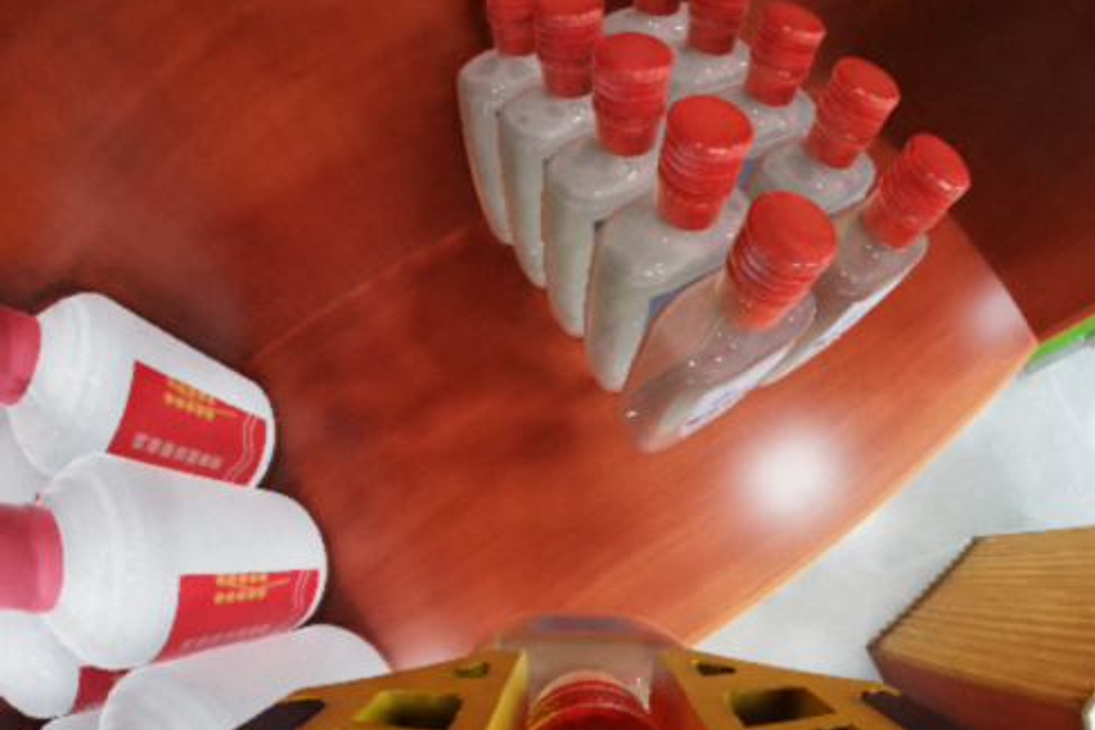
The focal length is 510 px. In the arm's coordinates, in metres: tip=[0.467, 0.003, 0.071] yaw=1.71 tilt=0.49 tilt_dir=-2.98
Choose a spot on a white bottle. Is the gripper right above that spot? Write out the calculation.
White bottle: at (129, 541)
Going straight down, the gripper lands at: (587, 646)
Error right in the picture ≈ -0.138 m
Error up in the picture ≈ 0.013 m
Picture right, in the arm's axes = (cos(yaw), sin(yaw)) = (cos(1.71), sin(1.71)) = (-0.139, 0.990)
Picture up, in the arm's axes = (-sin(yaw), cos(yaw)) = (-0.990, -0.139)
Move = error right × picture right + error up × picture up = -0.138 × (-0.139, 0.990) + 0.013 × (-0.990, -0.139) = (0.006, -0.138) m
New position = tip + move = (0.467, 0.003) + (0.006, -0.138) = (0.473, -0.135) m
Distance to move = √(0.006² + (-0.138)²) = 0.138 m
Lined up (within 0.02 m)? 0.138 ≥ 0.02, so no
